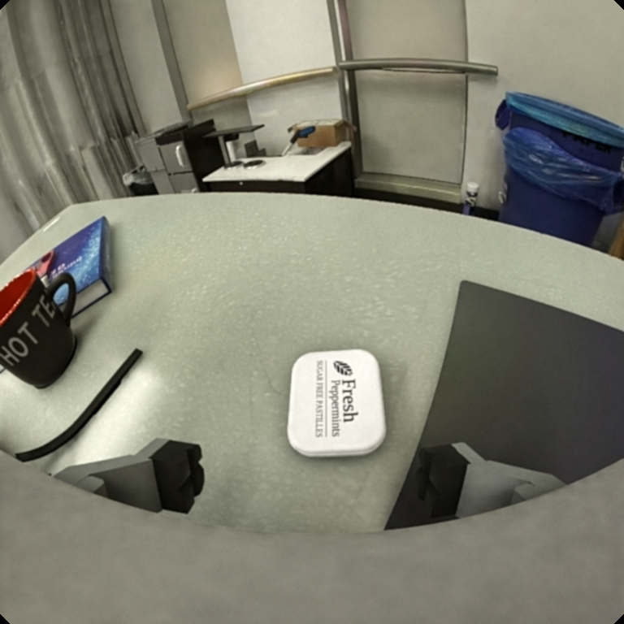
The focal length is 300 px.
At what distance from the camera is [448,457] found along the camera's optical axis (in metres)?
0.07

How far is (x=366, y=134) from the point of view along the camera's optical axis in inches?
60.21

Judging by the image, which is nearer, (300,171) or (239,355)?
(239,355)

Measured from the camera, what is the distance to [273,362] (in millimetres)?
190

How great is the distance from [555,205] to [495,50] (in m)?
0.78

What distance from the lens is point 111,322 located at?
0.24 m

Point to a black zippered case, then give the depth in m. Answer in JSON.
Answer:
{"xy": [115, 377], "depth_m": 0.191}

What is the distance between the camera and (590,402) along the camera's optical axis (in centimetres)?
12.5

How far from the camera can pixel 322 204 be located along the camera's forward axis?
0.34 m

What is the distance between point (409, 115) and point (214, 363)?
1.70 meters

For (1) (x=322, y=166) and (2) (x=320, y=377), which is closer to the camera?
(2) (x=320, y=377)

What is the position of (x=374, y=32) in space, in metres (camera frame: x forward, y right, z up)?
(1.043, 0.322, 1.449)

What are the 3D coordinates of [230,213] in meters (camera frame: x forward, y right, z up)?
(0.356, -0.103, 0.125)

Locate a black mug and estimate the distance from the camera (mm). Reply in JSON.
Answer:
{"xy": [26, 353], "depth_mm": 164}

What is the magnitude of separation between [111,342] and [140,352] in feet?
0.16

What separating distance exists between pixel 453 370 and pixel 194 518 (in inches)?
6.68

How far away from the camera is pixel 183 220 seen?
36.8cm

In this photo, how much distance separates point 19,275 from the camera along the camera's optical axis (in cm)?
18.9

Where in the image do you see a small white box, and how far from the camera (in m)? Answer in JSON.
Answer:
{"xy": [326, 422], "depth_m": 0.141}

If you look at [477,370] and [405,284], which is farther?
[405,284]
